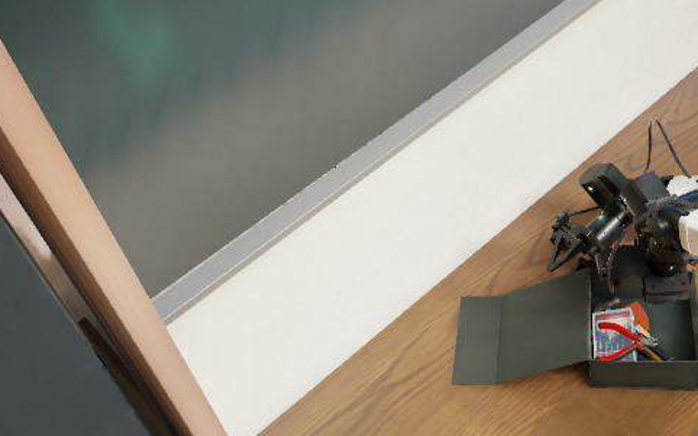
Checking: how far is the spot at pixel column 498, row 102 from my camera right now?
1.61 m

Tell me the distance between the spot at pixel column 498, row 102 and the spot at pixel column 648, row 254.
0.43 m

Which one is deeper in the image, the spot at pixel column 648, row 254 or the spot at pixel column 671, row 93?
the spot at pixel column 671, row 93

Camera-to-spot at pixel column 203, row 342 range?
1.40 m

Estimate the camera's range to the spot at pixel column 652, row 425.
1.43 m

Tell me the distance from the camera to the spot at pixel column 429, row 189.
1.59 m

